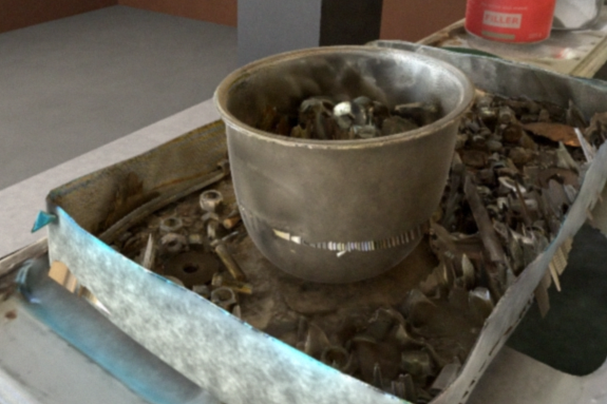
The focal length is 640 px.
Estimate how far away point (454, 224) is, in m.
0.40
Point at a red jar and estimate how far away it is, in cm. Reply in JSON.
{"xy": [504, 2], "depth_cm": 75.1}
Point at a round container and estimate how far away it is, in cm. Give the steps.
Pixel: (274, 177)
Opposite edges: (234, 187), (457, 134)
Size in the image = sqrt((457 - 234)^2 + (187 - 134)^2) = 229 px
True size: about 11.6 cm
Depth = focal length * true size / size in the image = 640 * 11.6 / 229 = 32.4 cm
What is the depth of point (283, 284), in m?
0.36
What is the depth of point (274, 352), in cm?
26.5
